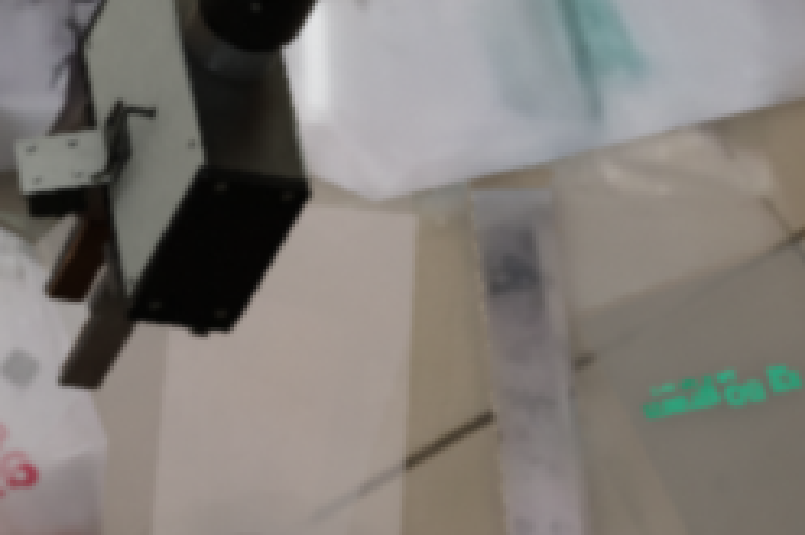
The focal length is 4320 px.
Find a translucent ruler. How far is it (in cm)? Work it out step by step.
Pixel: (540, 504)
Endpoints: (493, 420), (577, 411)
Apparent span = √((577 - 493)² + (420 - 411)²) = 84 px
Real span ≈ 3.7 cm
Distance = focal length × real span / apparent span = 4320 × 3.7 / 84 = 190.3 cm
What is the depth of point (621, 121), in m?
1.927
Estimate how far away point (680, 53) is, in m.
1.942
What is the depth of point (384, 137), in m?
1.906
